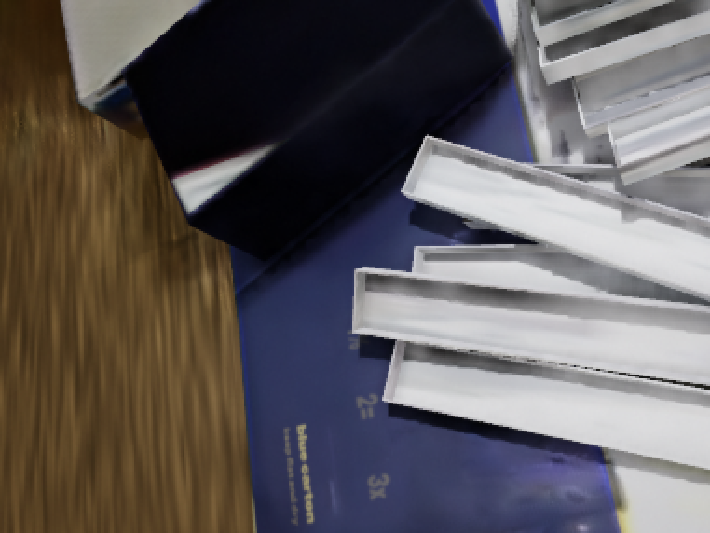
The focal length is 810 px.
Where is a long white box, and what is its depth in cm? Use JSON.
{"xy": [552, 207], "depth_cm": 65.7}
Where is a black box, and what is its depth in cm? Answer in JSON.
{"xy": [211, 109], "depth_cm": 69.8}
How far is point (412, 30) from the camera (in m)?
0.641
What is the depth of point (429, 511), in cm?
64.8
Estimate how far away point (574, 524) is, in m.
0.604
